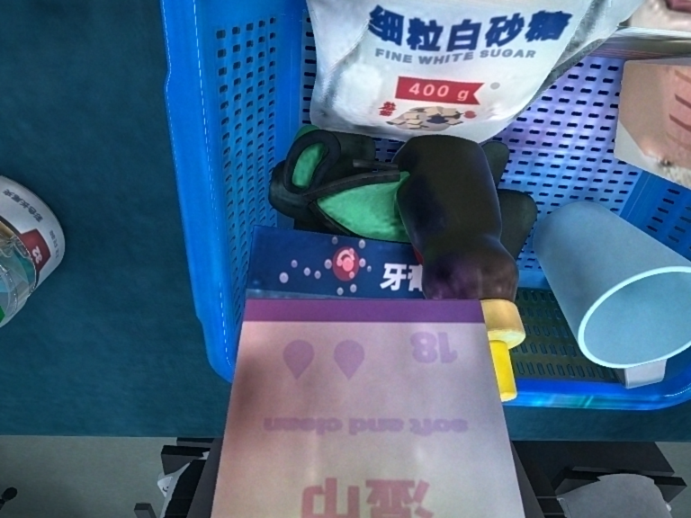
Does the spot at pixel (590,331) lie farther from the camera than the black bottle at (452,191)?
Yes.

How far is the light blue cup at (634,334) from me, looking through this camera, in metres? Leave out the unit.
0.289

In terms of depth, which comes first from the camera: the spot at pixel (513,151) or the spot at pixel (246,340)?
spot at pixel (246,340)

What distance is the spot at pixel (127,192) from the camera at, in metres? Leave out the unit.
0.316

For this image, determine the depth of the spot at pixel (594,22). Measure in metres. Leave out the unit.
0.172

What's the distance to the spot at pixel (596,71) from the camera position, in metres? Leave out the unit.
0.269

